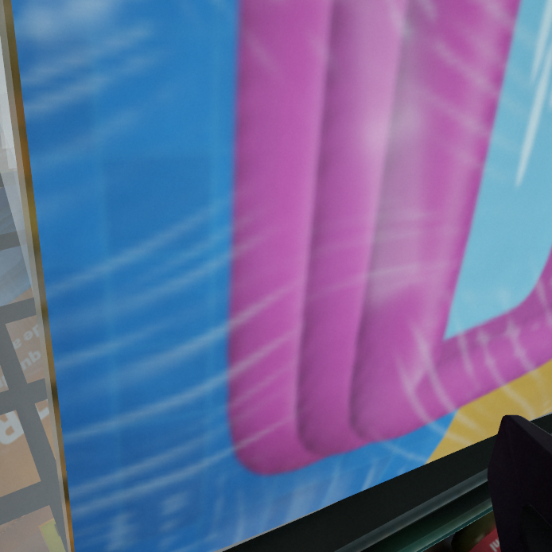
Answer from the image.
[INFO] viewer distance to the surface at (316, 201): 10 centimetres
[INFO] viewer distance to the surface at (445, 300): 13 centimetres
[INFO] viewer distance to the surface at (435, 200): 11 centimetres
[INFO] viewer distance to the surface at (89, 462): 11 centimetres
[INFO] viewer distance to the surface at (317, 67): 9 centimetres
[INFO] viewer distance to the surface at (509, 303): 14 centimetres
